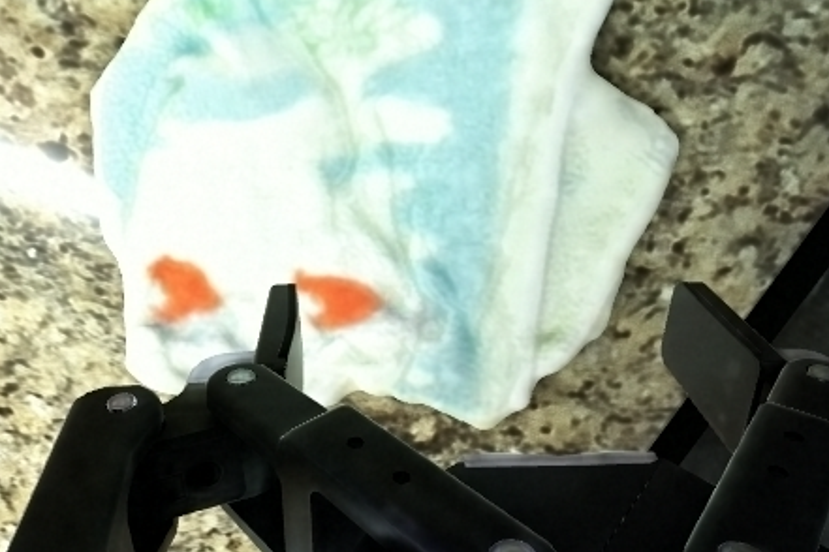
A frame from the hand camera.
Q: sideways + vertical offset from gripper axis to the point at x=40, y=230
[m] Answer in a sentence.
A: It's 0.160m left and 0.022m down.
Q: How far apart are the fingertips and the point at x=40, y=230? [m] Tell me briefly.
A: approx 0.192m
